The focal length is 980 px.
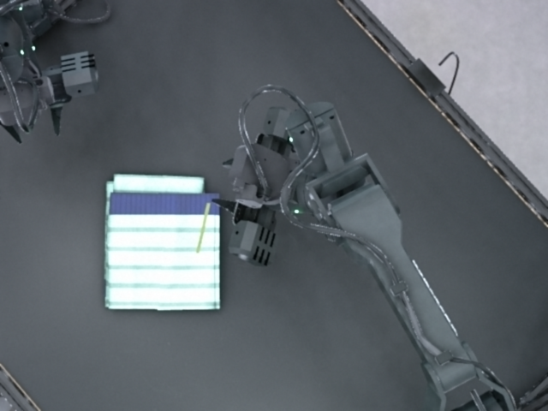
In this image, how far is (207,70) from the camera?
1436mm

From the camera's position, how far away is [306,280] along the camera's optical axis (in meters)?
1.397

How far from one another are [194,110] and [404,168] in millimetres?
317

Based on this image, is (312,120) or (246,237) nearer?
(312,120)

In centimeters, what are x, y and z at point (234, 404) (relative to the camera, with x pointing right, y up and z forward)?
(-5.6, -27.8, 136.8)

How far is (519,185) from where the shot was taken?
141.4 cm

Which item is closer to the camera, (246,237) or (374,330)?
(246,237)

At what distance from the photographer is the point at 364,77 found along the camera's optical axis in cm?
144.4

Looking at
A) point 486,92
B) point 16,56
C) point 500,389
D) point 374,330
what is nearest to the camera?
point 500,389

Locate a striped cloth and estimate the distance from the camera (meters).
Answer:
(182, 222), 1.368 meters

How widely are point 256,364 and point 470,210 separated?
38.1cm

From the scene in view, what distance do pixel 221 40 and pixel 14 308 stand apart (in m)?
0.487

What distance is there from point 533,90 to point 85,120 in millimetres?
1268

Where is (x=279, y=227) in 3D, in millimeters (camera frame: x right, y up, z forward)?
(8, -31, 1407)

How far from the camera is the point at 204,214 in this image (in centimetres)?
137.3

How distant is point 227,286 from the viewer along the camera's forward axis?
54.78 inches

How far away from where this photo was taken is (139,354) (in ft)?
4.505

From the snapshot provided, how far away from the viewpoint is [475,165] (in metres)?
1.431
